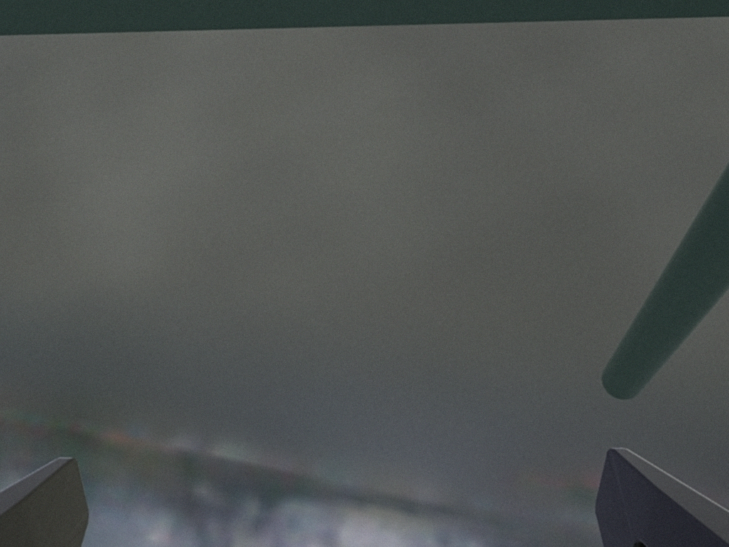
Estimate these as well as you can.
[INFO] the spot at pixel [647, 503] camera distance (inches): 3.7
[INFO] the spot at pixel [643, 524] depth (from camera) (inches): 3.7
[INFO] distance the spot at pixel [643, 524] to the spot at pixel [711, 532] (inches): 0.7
